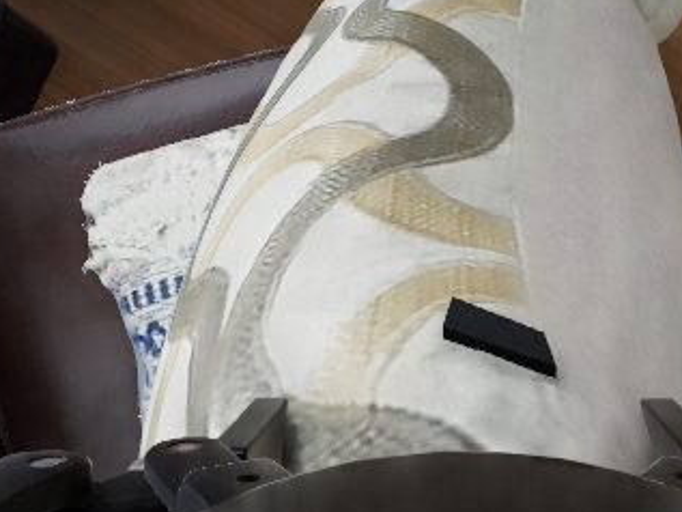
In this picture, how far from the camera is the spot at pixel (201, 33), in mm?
Roughly 1443 millimeters.
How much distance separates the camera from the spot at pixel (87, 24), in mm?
It's 1461 millimeters away.
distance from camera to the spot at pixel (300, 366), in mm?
181 millimeters.
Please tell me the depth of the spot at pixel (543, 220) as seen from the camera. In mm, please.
Depth: 218 millimeters.
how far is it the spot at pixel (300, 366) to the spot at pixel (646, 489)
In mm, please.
Around 134 millimeters, point to point.
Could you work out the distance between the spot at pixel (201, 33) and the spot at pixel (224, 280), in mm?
Best guess: 1266 millimeters.
